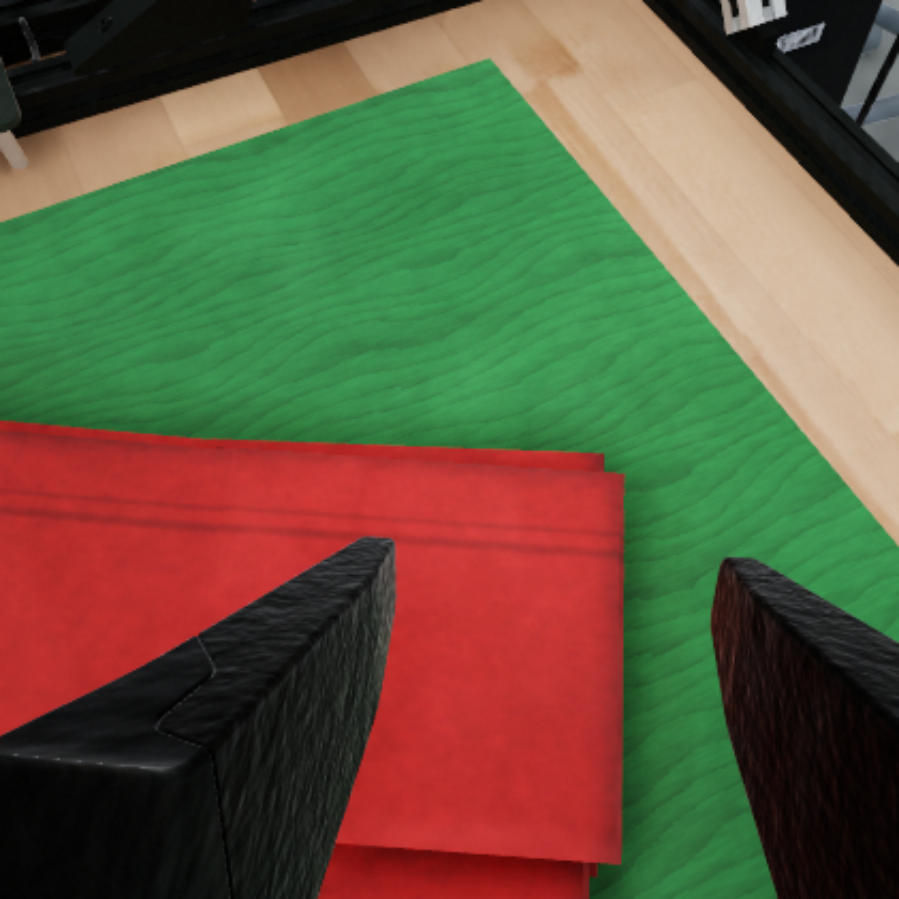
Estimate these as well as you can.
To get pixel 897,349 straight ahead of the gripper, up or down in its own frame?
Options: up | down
down

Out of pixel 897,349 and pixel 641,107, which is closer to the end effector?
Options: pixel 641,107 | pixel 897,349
pixel 897,349

